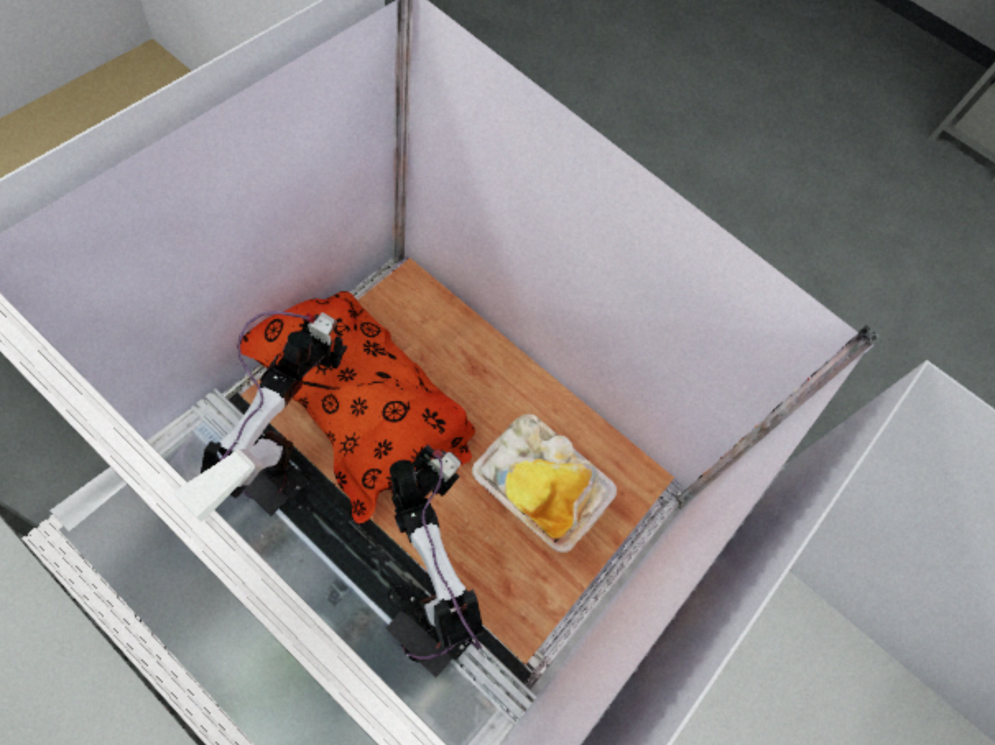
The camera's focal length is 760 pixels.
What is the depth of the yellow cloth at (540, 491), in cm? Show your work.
Real span ≈ 19.6 cm
Endpoints: (506, 477), (573, 504)
Span in pixels = √((573 − 506)² + (504 − 477)²) = 72 px
Depth = focal length × real span / span in pixels = 760 × 19.6 / 72 = 206.9 cm
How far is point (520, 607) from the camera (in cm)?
202.3
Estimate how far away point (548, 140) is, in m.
1.699
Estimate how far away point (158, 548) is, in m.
1.969
